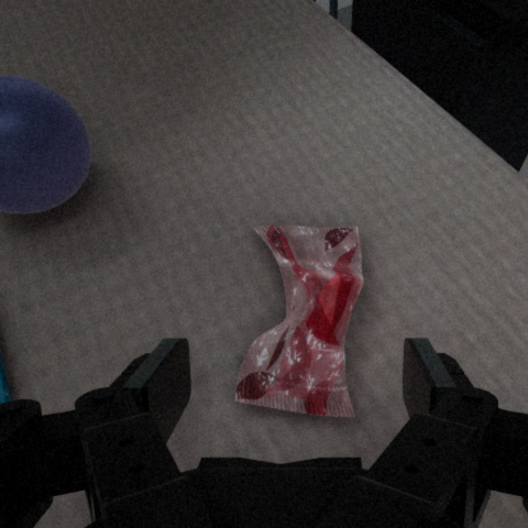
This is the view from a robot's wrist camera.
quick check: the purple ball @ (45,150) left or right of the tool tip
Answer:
left
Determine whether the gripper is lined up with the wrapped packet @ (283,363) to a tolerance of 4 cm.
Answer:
yes
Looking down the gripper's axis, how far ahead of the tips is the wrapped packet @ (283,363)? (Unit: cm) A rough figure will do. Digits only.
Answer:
3
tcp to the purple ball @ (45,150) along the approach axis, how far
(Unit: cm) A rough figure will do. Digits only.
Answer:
7
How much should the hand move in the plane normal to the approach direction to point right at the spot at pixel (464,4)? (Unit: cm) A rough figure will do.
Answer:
right by 11, up by 17
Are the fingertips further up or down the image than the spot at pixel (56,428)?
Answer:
up
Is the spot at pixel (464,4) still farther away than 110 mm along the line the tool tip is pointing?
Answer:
yes
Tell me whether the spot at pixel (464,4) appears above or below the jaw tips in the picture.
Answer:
above
